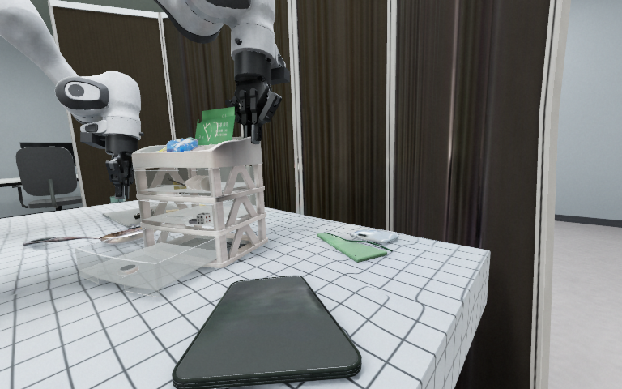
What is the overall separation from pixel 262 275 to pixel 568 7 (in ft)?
2.240

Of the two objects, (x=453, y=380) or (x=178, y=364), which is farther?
(x=453, y=380)

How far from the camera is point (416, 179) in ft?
2.755

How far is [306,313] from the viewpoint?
31.2 cm

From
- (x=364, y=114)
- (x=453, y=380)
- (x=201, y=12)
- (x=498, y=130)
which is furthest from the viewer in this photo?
(x=364, y=114)

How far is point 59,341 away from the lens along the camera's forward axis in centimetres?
29.6

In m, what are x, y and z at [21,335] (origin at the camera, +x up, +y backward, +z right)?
(-0.166, -0.308, -0.340)

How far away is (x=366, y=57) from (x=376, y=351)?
98.2 cm

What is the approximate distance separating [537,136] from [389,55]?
0.577m

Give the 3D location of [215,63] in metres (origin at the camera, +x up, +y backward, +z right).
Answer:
(0.738, -1.479, -0.537)

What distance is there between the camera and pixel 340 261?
0.487 meters

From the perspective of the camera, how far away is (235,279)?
43.1cm

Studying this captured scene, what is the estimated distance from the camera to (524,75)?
0.511 meters

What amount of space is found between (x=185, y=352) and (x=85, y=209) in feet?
3.871

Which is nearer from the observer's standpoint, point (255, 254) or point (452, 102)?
point (255, 254)

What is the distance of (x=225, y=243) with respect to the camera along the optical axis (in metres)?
0.480

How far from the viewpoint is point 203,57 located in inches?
58.42
